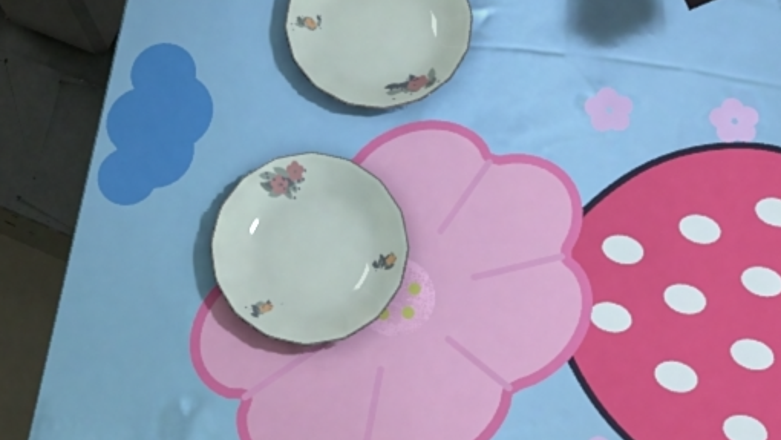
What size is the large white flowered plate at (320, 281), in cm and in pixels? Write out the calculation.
Physical size ≈ 11.4 cm
Edges: (213, 264), (407, 232)
Apparent size = sqrt((407 - 213)^2 + (264 - 232)^2) = 197 px
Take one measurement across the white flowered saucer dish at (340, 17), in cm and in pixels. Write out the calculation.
Physical size ≈ 11.4 cm
Edges: (289, 46), (468, 1)
Apparent size = sqrt((468 - 289)^2 + (46 - 1)^2) = 185 px
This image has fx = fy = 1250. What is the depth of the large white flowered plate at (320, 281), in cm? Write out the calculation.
Distance = focal length * physical size / apparent size = 1250 * 11.4 / 197 = 72.3 cm
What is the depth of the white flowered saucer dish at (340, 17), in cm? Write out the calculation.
Distance = focal length * physical size / apparent size = 1250 * 11.4 / 185 = 77.0 cm
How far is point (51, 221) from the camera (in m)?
1.255
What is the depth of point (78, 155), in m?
1.277
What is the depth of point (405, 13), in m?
0.789
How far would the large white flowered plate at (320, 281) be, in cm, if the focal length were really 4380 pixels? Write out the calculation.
Distance = focal length * physical size / apparent size = 4380 * 11.4 / 197 = 253.5 cm
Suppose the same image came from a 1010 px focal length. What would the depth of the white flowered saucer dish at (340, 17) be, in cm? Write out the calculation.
Distance = focal length * physical size / apparent size = 1010 * 11.4 / 185 = 62.2 cm
